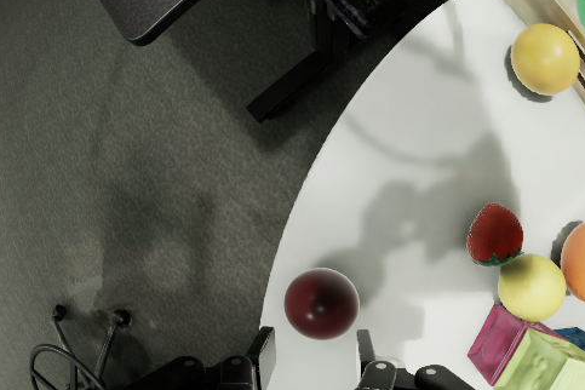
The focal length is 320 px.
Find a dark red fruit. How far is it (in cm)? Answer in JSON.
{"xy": [308, 299], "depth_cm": 19.6}
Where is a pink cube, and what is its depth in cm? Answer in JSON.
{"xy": [485, 359], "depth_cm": 22.1}
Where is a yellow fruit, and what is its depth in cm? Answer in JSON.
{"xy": [549, 64], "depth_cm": 19.3}
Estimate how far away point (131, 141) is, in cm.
97.4
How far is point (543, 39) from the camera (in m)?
0.19
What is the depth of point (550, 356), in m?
0.16
